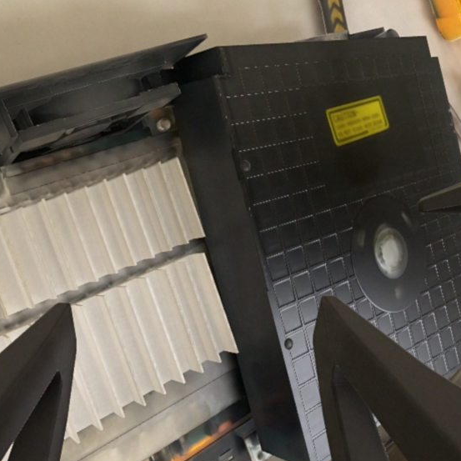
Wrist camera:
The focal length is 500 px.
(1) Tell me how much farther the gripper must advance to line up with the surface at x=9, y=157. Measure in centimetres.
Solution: 7.4 cm.
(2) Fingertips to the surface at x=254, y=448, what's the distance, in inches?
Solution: 5.0 in.
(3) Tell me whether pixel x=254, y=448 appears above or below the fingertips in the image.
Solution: Below.
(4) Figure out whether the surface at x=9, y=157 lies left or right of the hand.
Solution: Left.
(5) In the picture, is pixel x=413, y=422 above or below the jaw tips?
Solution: Below.
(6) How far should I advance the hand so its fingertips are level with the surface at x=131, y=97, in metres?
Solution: 0.090 m.
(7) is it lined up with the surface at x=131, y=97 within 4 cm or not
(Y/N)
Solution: Y.
